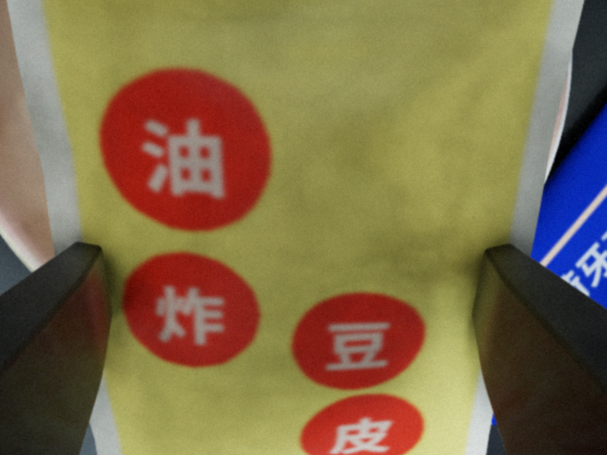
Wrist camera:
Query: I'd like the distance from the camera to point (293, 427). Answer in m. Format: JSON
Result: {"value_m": 0.129}
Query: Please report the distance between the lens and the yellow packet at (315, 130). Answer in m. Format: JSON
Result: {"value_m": 0.100}
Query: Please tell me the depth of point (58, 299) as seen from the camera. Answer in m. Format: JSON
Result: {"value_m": 0.095}
